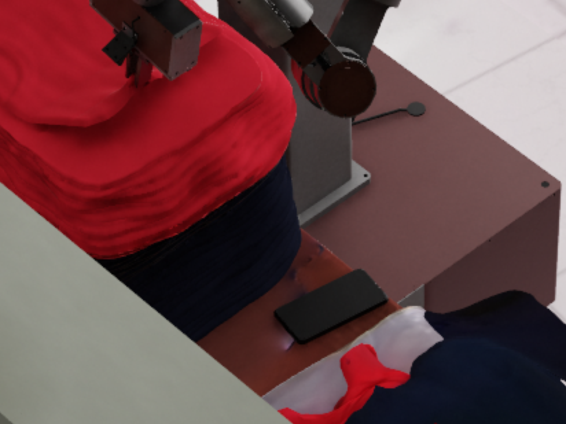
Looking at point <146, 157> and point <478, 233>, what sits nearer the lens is point <146, 157>.
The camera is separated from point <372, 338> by 437 cm.
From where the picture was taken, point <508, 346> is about 429 cm away.
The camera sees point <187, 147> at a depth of 425 cm.
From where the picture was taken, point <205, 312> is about 438 cm away.
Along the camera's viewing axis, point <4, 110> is 428 cm out.
